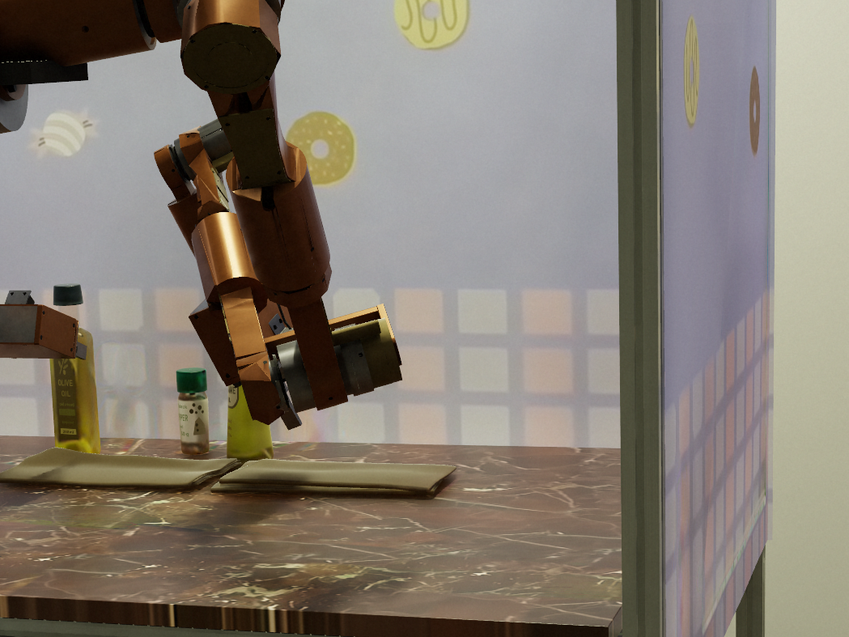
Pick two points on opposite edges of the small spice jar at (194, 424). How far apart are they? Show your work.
True span ≈ 7.3 cm
Endpoints: (192, 393), (196, 454)
Apparent span = √((196 - 192)² + (454 - 393)²) = 61 px
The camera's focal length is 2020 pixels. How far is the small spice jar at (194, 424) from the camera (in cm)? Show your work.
Distance from the camera = focal length · true span / apparent span = 2020 · 7.3 / 61 = 241.7 cm
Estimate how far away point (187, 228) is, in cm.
205.4
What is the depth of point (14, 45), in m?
1.538
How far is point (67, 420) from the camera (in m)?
2.370
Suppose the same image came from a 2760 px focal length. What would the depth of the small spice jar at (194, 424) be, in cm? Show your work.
Distance from the camera = focal length · true span / apparent span = 2760 · 7.3 / 61 = 330.3 cm
